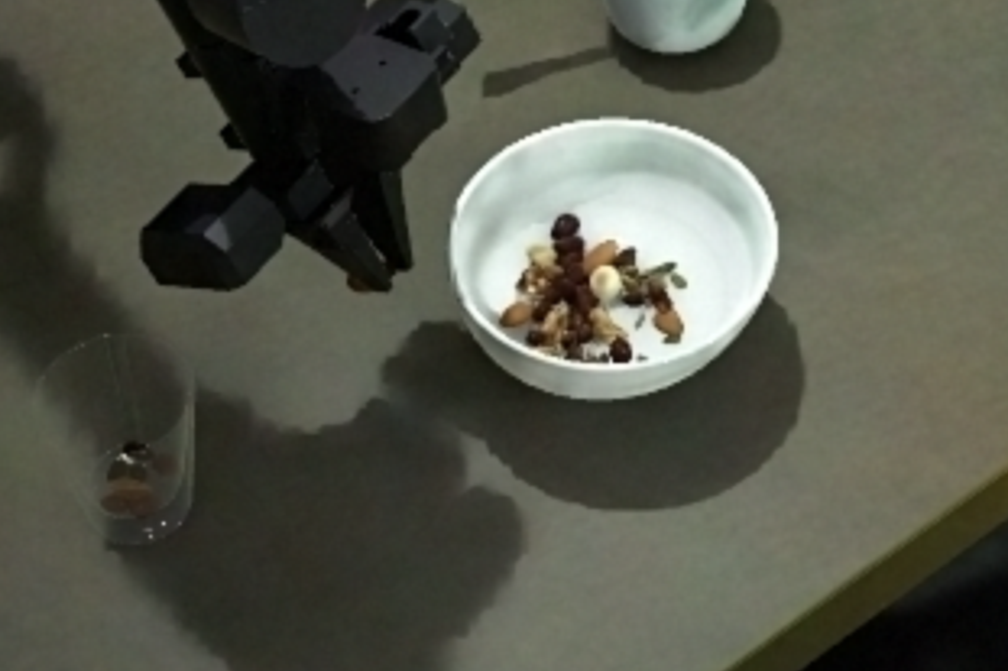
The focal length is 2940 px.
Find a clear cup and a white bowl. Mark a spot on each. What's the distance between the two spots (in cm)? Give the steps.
Clear cup: pixel (150, 393), depth ≈ 140.1 cm
White bowl: pixel (734, 228), depth ≈ 146.9 cm
Difference across the image ≈ 29.0 cm
Depth difference = 146.9 - 140.1 = 6.8 cm
Distance = √(difference across the image² + depth difference²) = √(29.0² + 6.8²) = 29.8 cm
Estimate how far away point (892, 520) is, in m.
1.40
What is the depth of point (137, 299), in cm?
150.7
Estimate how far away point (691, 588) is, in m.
1.38
